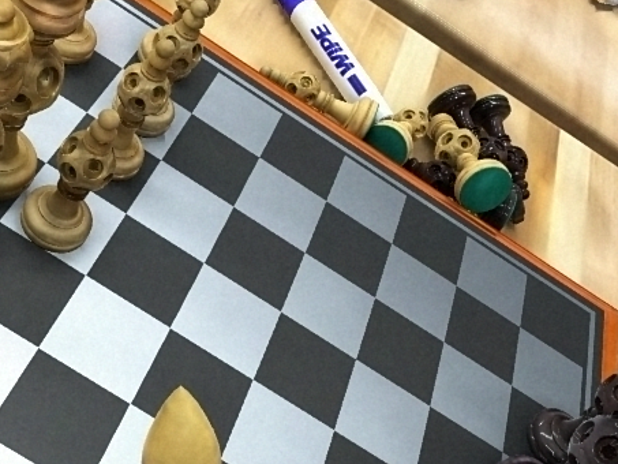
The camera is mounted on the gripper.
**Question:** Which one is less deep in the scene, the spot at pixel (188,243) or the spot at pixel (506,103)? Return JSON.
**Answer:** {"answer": "spot at pixel (188,243)"}

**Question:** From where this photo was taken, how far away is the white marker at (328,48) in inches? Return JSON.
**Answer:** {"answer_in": 20}

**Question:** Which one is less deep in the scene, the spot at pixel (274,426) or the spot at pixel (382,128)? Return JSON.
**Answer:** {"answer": "spot at pixel (274,426)"}

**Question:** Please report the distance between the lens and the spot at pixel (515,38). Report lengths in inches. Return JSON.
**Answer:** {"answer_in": 27}

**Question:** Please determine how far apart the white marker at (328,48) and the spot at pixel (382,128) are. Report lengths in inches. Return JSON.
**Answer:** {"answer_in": 3}

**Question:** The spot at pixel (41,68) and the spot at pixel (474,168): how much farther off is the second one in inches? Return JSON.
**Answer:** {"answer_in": 8}

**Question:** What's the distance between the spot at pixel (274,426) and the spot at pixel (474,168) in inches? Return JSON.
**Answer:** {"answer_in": 8}

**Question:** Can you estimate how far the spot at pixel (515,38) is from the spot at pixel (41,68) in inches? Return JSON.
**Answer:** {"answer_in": 19}

